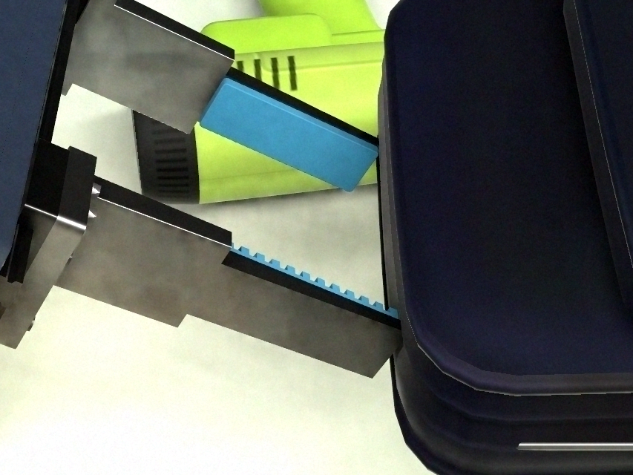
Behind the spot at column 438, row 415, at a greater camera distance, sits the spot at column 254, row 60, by 21.7 centimeters.
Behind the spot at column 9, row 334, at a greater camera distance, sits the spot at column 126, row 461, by 19.9 centimeters.
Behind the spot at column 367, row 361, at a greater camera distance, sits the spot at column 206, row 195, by 20.9 centimeters.
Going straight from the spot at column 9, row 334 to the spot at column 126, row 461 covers 20.8 centimeters.
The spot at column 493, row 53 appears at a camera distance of 34.7 centimeters.
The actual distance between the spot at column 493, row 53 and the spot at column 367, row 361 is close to 9.1 centimeters.
